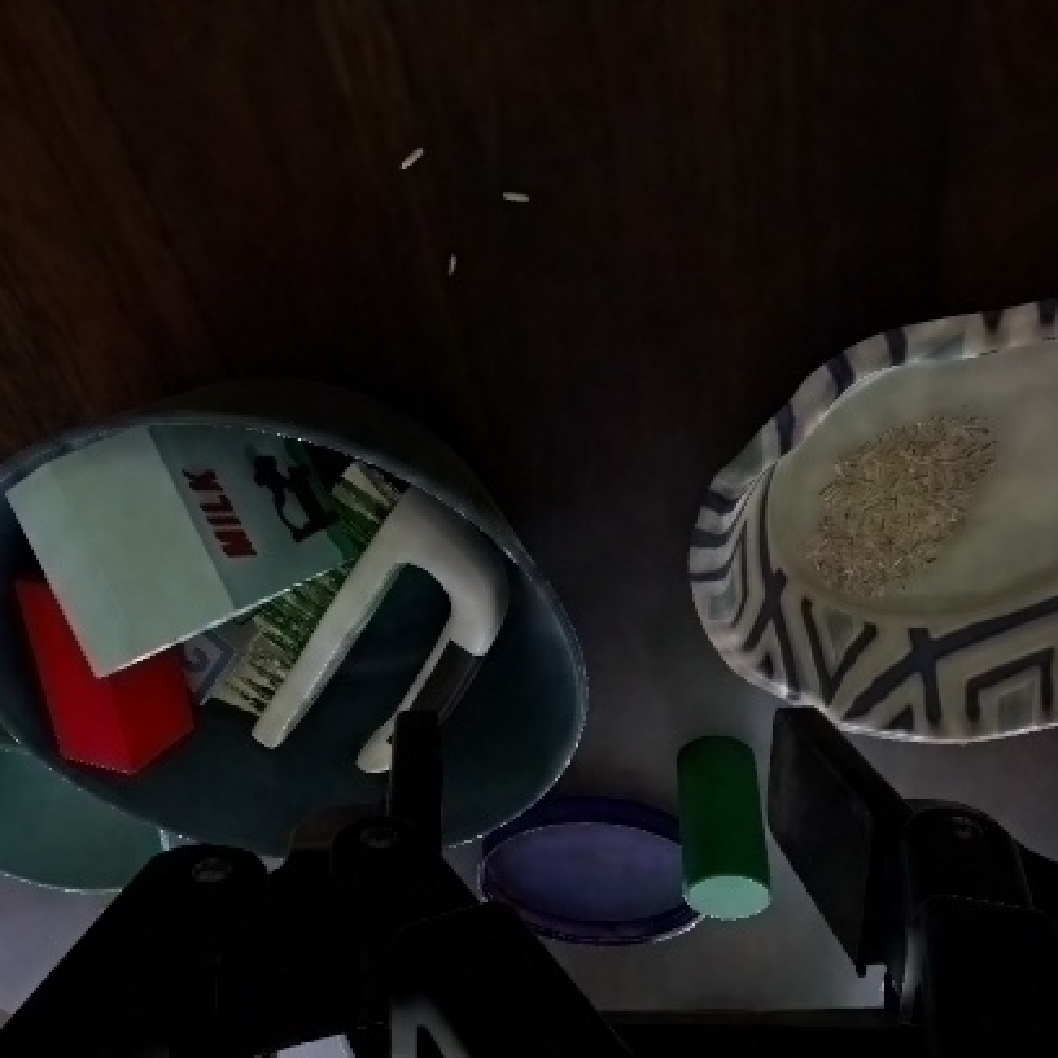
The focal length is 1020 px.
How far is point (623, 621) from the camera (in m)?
0.34
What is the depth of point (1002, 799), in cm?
38.6
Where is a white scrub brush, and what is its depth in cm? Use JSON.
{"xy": [304, 610], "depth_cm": 30.9}
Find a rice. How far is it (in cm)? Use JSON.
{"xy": [885, 535], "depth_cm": 30.0}
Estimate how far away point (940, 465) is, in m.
0.28
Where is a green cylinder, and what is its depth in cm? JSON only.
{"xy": [722, 888], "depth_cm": 34.1}
